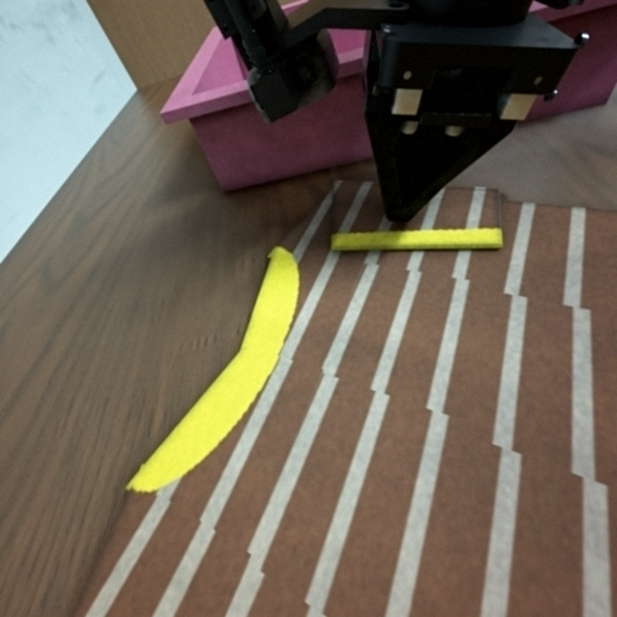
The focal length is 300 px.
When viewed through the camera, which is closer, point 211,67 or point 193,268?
point 193,268

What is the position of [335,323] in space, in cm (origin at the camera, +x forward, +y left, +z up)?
(17.4, -1.5, -0.9)

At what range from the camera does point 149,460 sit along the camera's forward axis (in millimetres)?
149

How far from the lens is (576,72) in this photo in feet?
0.77

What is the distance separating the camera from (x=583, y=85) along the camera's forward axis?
0.790 feet

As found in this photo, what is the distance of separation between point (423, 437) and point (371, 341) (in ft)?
0.17

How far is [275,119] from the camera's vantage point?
0.453 ft

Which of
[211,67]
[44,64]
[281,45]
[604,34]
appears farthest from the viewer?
[44,64]

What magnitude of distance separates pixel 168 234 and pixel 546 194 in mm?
296

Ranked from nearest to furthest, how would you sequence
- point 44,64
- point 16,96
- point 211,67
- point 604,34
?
point 604,34
point 211,67
point 16,96
point 44,64

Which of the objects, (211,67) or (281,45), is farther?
(211,67)

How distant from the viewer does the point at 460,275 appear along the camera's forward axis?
0.17 meters

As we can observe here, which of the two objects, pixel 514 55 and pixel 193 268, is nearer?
pixel 514 55

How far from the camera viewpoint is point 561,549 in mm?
101

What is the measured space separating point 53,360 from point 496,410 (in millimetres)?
270

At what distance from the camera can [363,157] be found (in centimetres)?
27.8

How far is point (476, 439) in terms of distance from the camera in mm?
125

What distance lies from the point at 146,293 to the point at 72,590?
169mm

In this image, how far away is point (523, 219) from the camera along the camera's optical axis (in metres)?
0.19

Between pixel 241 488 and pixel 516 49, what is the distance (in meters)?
0.19

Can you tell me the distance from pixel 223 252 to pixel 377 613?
0.22 meters

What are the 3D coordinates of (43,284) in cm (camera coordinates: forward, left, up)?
(26.9, 23.4, 2.1)

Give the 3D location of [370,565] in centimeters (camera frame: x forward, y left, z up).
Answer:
(10.9, -2.2, -9.2)
